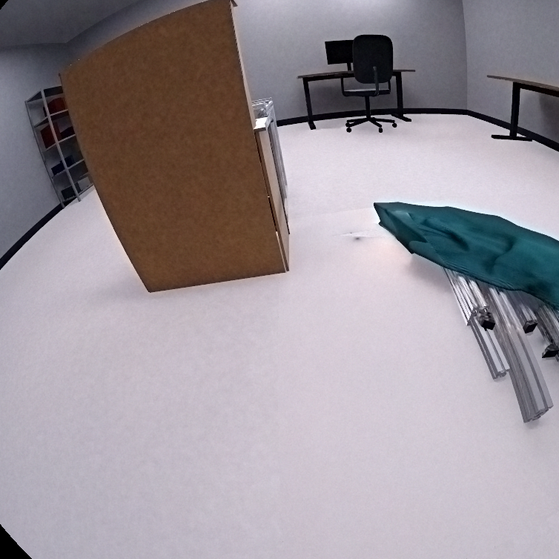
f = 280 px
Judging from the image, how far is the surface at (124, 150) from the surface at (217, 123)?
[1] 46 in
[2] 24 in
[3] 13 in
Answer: 3
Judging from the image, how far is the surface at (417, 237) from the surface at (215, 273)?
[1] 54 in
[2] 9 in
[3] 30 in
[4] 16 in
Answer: 3
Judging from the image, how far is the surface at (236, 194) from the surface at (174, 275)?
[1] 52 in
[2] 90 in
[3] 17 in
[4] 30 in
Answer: 3
